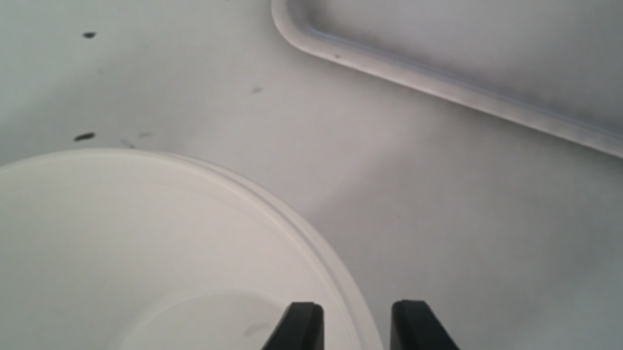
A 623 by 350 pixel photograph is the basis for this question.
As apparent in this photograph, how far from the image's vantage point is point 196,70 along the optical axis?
1.039 feet

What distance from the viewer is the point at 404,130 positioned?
0.992ft

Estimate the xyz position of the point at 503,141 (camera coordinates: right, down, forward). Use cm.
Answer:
(8.7, -1.5, 29.9)

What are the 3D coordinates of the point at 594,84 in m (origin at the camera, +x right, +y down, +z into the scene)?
(0.130, -0.042, 0.302)

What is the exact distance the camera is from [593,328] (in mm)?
271

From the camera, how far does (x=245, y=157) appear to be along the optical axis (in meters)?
0.30

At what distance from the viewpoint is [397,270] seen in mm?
283

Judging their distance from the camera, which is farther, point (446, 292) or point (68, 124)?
point (68, 124)

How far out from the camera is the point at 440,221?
288mm

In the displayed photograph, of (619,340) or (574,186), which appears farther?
(574,186)

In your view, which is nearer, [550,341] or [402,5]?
[550,341]

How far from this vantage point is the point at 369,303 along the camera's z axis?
10.98 inches

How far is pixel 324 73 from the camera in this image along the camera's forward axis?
31.3 cm

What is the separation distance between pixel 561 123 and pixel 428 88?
0.193 ft

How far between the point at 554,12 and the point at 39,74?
0.815 feet

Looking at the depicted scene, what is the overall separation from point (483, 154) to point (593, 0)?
96 mm

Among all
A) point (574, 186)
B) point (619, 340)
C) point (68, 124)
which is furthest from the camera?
point (68, 124)

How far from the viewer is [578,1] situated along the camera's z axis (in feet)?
1.04

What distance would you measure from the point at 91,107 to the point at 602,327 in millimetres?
246

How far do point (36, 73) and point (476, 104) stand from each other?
0.21m

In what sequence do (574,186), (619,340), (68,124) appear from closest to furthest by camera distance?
(619,340) → (574,186) → (68,124)

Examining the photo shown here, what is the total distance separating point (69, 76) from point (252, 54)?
8.8 cm

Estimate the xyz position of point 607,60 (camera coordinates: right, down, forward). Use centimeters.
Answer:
(13.8, -5.3, 30.6)
